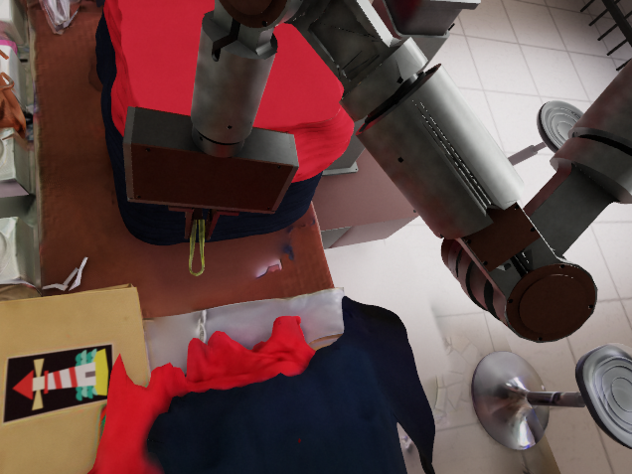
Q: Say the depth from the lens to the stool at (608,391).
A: About 117.2 cm
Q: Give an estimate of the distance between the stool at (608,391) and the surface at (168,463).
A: About 132.6 cm
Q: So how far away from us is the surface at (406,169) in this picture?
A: About 25.0 cm
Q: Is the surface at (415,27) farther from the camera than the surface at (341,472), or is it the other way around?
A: The surface at (415,27)
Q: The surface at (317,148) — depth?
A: About 59.0 cm
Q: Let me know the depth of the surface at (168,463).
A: About 48.1 cm
